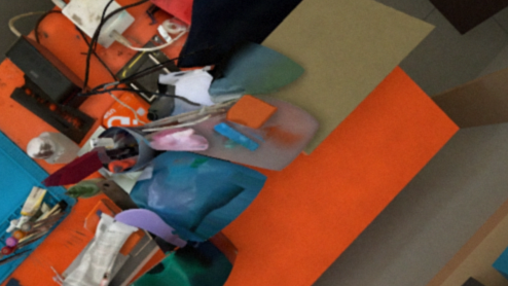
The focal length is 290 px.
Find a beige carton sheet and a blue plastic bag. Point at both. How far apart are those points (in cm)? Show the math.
Beige carton sheet: pixel (340, 22), depth ~ 54.6 cm
Blue plastic bag: pixel (185, 181), depth ~ 52.4 cm
Offset across the image ~ 41.5 cm
Depth offset = 54.6 - 52.4 = 2.2 cm
Distance = sqrt(offset across the image**2 + depth offset**2) = sqrt(41.5**2 + 2.2**2) = 41.6 cm
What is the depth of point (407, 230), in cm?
87.2
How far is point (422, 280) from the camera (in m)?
0.67
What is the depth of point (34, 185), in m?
0.62
